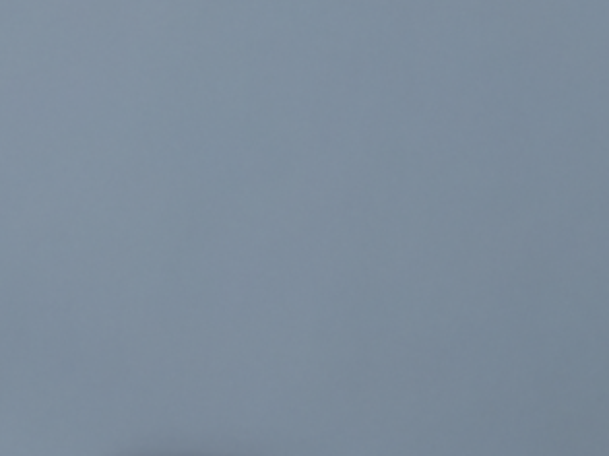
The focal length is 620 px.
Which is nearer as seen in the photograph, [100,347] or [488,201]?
[100,347]

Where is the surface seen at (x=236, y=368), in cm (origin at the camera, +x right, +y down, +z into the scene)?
(-2.1, 4.3, 18.5)

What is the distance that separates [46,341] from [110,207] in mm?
51

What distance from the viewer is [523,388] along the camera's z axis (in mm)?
191

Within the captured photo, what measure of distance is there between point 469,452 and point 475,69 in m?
0.135

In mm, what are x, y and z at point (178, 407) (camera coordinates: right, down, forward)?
(-38, 54, 177)

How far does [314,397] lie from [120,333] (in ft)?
0.209

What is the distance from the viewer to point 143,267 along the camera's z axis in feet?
0.648

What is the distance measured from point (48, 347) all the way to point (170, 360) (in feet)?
0.129

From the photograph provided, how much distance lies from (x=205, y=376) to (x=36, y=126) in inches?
4.37

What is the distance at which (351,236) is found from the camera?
20.9cm

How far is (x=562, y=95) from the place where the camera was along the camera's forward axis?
0.791ft

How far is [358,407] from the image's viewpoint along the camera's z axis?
0.601 feet

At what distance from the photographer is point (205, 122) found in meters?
0.225

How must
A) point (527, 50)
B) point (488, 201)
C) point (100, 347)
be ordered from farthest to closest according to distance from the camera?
1. point (527, 50)
2. point (488, 201)
3. point (100, 347)

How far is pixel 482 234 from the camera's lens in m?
0.214

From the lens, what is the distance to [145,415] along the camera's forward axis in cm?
17.5

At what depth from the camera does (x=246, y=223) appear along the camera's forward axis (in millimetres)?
208

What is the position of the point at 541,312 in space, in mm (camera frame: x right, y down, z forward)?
(72, 27, 203)

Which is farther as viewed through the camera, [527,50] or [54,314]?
[527,50]

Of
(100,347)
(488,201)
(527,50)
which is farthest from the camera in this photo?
(527,50)

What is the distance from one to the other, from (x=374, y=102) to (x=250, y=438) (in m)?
0.126
